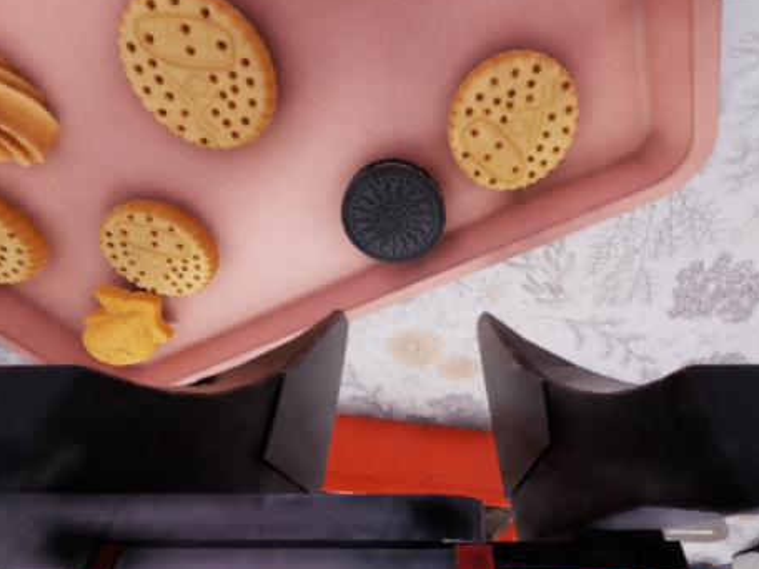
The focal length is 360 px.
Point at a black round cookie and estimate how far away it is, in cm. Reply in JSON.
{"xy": [398, 222], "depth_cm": 16.0}
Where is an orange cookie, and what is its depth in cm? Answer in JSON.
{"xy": [130, 316], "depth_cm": 18.8}
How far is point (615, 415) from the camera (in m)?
0.050
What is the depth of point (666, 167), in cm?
14.3
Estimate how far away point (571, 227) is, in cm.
15.5
